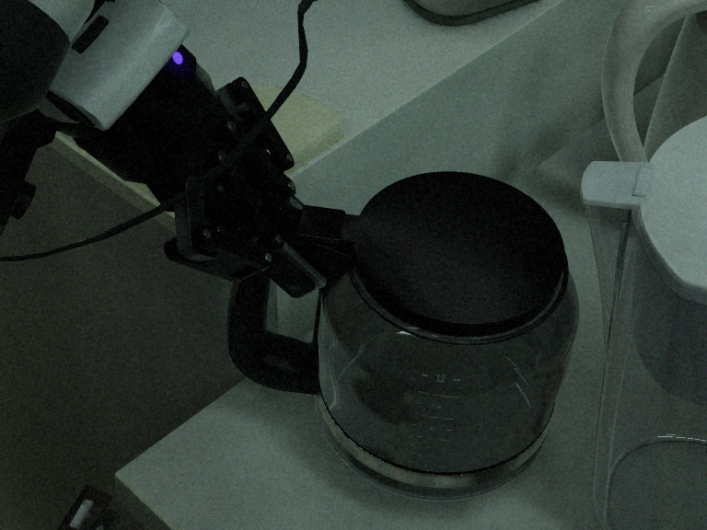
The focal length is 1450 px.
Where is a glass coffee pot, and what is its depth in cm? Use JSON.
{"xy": [403, 324], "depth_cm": 78.4}
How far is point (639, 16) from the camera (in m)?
0.90
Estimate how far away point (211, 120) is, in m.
0.79
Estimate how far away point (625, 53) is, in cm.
91.5
